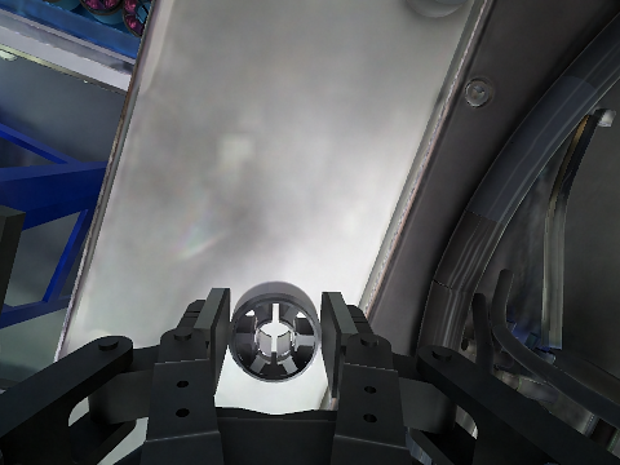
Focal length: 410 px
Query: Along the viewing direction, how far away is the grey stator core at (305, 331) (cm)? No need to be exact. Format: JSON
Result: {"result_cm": 16}
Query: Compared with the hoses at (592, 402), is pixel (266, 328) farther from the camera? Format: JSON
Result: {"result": true}
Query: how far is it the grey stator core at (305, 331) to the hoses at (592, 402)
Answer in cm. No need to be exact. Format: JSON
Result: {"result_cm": 9}
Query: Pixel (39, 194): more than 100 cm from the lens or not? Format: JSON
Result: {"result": false}
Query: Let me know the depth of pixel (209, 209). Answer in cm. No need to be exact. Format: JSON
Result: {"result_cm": 21}
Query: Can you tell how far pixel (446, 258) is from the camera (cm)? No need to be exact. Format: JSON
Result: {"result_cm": 20}
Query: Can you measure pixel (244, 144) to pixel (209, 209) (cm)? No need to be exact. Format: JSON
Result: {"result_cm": 4}
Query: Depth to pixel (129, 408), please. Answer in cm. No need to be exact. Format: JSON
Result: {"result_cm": 10}
